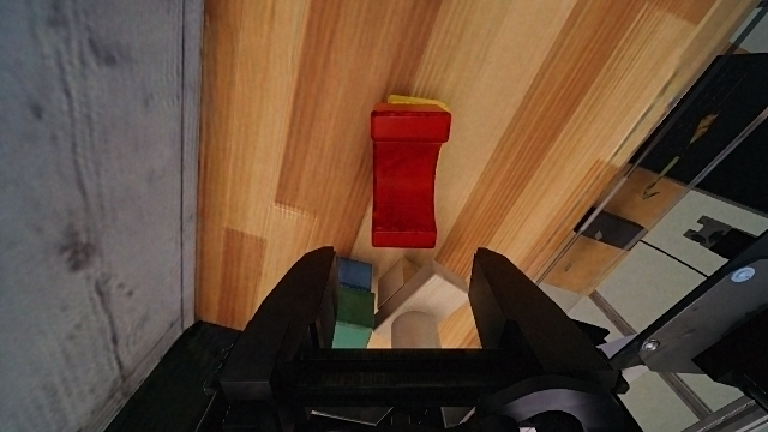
The left/right displacement of the red block @ (405,190) relative to the tool tip is 2 mm to the right.
The side offset from the fingertips to point (321,118) works out to 44 mm to the left.
The lateral offset of the flat wooden block @ (433,293) from the gripper fingertips is 21 mm to the right.
Measured sideways from the fingers, the position of point (312,11) is 42 mm to the left.
Point (295,232) is positioned to the gripper's left.
